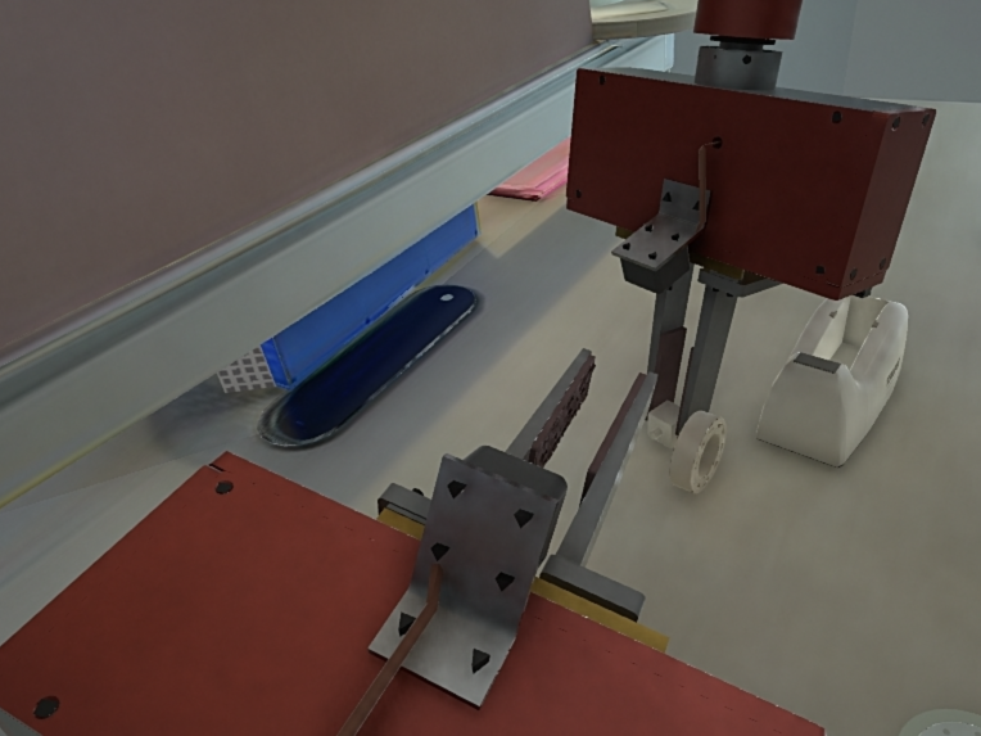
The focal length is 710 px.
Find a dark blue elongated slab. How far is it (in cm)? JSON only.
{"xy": [319, 402], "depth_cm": 47.2}
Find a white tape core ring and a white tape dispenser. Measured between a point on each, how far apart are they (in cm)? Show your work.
White tape core ring: pixel (697, 463), depth ≈ 35.6 cm
White tape dispenser: pixel (863, 357), depth ≈ 39.0 cm
Gap across the image ≈ 11.2 cm
Depth gap = 39.0 − 35.6 = 3.4 cm
Distance = √(gap across the image² + depth gap²) = √(11.2² + 3.4²) = 11.7 cm
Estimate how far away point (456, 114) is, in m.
0.51
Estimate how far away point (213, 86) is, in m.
0.34
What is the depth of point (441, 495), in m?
0.16
